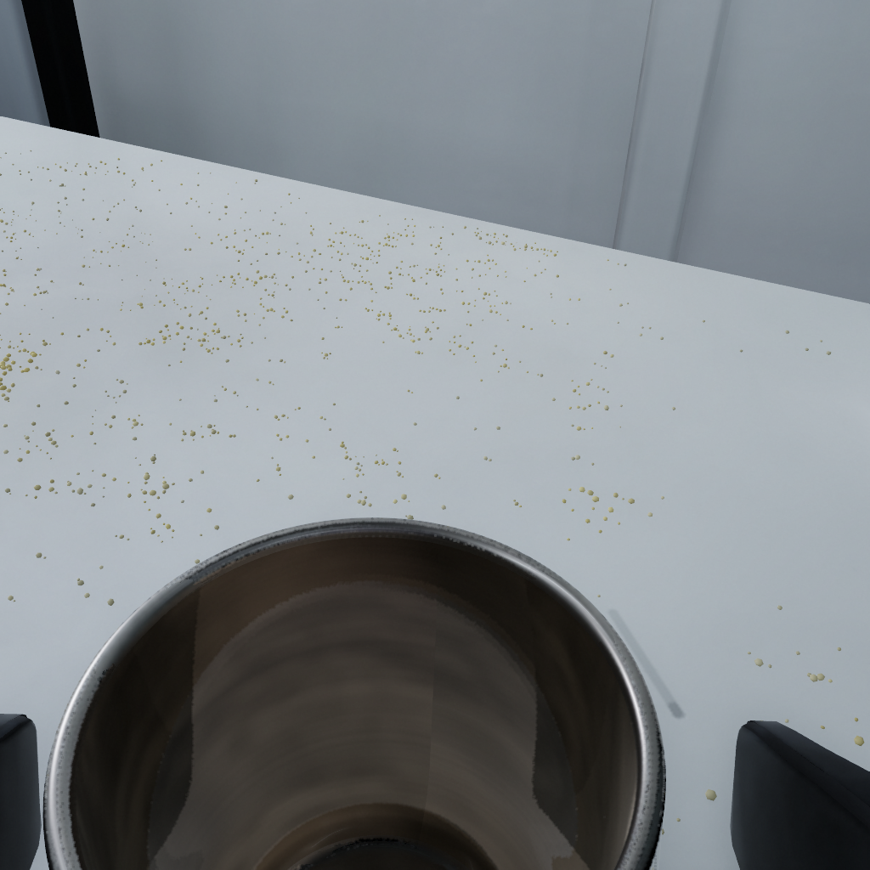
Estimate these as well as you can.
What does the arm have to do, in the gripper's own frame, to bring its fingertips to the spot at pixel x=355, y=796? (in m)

Shift 0.008 meters to the left, 0.026 meters down and 0.030 meters forward.

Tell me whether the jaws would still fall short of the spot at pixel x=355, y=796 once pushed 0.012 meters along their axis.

yes

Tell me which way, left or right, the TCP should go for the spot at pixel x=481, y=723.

Right, I think.

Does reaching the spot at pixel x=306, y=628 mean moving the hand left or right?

Left, I think.

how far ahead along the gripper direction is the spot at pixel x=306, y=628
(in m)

Close to 0.013 meters.

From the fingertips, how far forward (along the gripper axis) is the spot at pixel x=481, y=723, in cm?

Roughly 1.7 centimeters.

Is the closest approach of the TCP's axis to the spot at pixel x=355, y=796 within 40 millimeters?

yes

